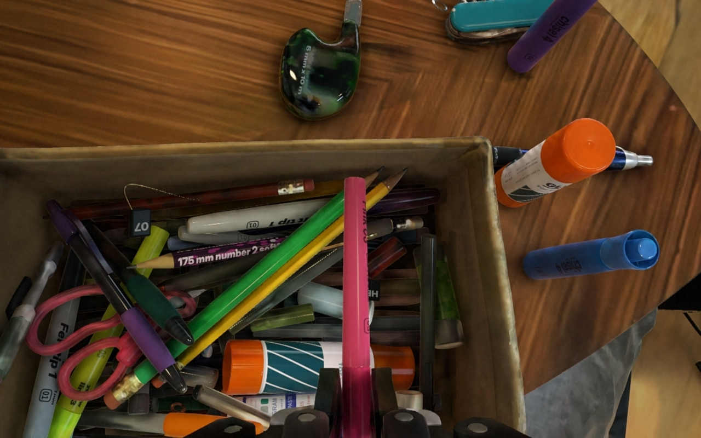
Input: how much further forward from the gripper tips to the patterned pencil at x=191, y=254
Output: approximately 9.8 centimeters
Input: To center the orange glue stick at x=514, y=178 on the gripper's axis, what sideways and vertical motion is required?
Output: right: 9.3 centimeters, up: 6.7 centimeters
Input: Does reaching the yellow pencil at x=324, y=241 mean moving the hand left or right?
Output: left
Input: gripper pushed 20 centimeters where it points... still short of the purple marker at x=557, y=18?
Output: no
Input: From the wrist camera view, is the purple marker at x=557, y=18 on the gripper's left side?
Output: no
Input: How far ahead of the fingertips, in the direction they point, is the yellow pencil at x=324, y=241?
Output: approximately 9.9 centimeters
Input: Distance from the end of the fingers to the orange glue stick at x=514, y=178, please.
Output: approximately 18.8 centimeters
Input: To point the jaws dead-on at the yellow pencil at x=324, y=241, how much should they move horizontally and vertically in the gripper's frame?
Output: left: 1.5 centimeters, up: 3.8 centimeters
